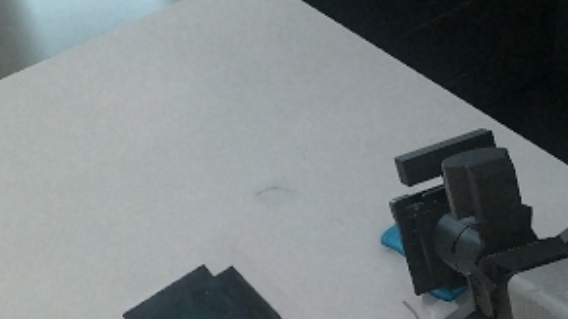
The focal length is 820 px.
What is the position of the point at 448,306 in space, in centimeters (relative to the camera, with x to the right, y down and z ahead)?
(17.1, 15.3, 83.9)

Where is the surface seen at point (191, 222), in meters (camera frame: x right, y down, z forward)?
(-0.110, 0.076, 0.986)

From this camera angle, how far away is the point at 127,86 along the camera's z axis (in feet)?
4.01

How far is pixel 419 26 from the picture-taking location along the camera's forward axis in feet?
6.09

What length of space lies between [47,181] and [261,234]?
1.027 ft

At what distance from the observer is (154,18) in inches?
53.55

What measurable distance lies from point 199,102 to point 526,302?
69.2 centimetres

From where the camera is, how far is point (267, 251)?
933 mm

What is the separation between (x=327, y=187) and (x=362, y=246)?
0.11 metres

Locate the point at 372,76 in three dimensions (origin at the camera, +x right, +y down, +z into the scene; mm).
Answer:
(127, -118, 1157)

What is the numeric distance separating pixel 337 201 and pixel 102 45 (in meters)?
0.54

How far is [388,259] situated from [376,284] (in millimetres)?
38

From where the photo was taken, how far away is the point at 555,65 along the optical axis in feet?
7.62

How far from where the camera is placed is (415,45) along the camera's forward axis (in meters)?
1.89

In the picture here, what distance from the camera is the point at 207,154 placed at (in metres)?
1.08

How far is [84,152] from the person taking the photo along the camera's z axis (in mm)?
1116

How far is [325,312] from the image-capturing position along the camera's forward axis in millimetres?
857
